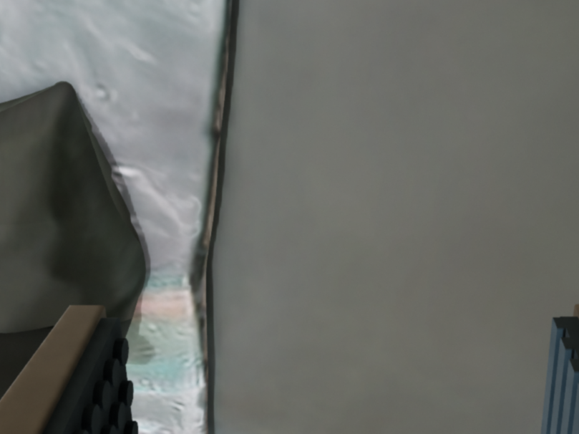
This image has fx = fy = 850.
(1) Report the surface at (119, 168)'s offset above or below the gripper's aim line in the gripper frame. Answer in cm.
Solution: 4.3 centimeters down
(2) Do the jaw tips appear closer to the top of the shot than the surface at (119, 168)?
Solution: no
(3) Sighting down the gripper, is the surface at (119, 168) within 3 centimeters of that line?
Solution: no
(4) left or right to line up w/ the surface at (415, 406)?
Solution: right
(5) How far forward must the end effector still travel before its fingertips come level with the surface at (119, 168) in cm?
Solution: 16.8 centimeters
